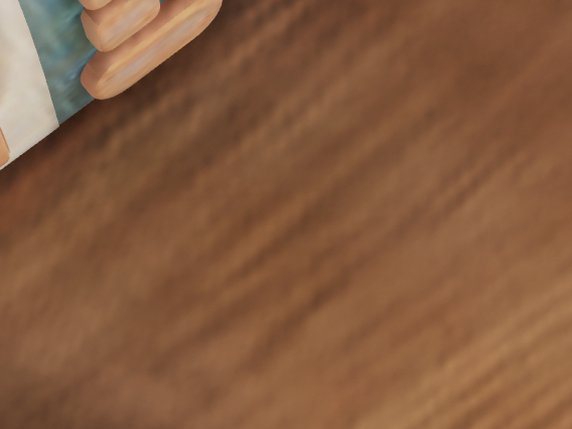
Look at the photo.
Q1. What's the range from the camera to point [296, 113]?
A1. about 29 cm

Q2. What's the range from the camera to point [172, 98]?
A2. about 29 cm

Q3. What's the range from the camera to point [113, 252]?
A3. about 28 cm

